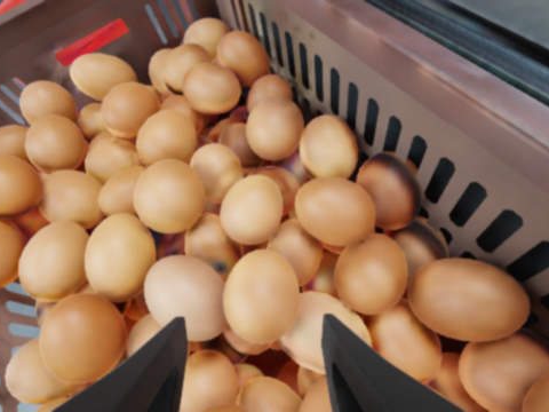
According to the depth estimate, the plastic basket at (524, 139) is 123 mm from the camera.
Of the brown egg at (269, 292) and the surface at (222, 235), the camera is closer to the brown egg at (269, 292).
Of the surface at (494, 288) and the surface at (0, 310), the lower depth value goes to the surface at (494, 288).
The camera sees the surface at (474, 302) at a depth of 155 mm.
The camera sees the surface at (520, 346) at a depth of 162 mm.
